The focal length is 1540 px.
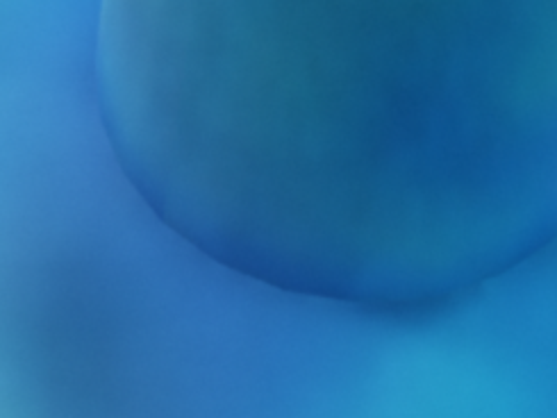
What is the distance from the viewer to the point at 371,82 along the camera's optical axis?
2.8cm

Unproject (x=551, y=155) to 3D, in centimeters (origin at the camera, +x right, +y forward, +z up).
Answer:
(0.5, 3.2, 0.1)

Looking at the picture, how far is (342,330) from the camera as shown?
0.034m

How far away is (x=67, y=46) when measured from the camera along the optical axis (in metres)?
0.037

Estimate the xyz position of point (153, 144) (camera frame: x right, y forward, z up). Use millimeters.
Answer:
(-3, 33, 1)

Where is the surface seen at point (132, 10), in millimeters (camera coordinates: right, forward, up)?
(-3, 31, 4)

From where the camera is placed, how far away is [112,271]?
34mm

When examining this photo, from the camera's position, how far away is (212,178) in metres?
0.032

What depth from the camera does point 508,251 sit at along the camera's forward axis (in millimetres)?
34

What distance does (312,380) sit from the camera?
34 millimetres

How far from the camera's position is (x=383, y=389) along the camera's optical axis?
0.034 metres

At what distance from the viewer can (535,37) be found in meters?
0.028
